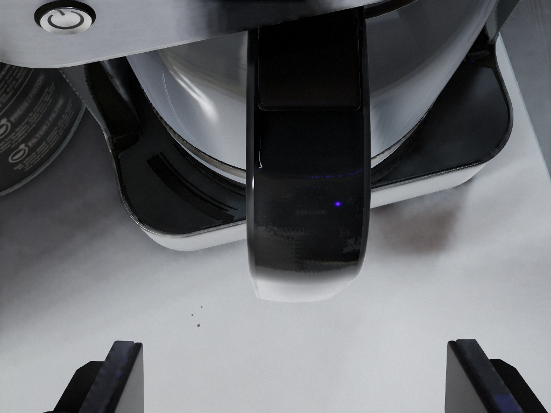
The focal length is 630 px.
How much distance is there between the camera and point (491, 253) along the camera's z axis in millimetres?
349

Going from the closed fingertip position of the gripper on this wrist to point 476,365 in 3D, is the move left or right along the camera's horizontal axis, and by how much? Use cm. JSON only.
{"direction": "right", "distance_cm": 4.0}

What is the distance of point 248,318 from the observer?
0.34 meters

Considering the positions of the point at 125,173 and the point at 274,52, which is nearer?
the point at 274,52

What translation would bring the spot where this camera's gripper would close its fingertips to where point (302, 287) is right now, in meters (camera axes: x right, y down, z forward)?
(0.003, -0.017, 0.016)

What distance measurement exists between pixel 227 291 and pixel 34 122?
13.3 centimetres

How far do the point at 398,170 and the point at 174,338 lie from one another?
148 mm

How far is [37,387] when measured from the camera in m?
0.33

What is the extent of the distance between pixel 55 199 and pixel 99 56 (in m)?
0.25

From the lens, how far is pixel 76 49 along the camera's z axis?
12.0 cm

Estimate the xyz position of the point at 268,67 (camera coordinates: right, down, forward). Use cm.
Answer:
(-0.2, -3.3, 15.1)

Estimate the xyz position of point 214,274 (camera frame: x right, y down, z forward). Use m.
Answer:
(-0.033, 0.037, 0.345)

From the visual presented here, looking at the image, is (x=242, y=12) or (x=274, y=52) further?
(x=274, y=52)

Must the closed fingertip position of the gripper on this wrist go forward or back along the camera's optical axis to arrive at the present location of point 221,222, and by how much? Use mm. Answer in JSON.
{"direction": "forward", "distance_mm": 137}

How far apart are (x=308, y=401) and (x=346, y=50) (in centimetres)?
22.6

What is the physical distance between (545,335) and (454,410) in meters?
0.22

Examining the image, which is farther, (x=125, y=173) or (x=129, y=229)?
(x=129, y=229)

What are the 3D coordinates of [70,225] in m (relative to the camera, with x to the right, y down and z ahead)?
(-0.114, 0.011, 0.351)

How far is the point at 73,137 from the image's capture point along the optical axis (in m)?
0.36

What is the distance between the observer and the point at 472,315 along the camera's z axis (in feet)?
1.12

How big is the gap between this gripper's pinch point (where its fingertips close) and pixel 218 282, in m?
0.18

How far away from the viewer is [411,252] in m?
0.35

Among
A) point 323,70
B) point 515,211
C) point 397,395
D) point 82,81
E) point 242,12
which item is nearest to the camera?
point 242,12

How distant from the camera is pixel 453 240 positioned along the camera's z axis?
350mm

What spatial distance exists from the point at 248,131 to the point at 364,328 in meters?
0.21

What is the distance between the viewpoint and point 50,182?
357 mm

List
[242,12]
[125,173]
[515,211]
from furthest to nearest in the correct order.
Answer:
[515,211] → [125,173] → [242,12]
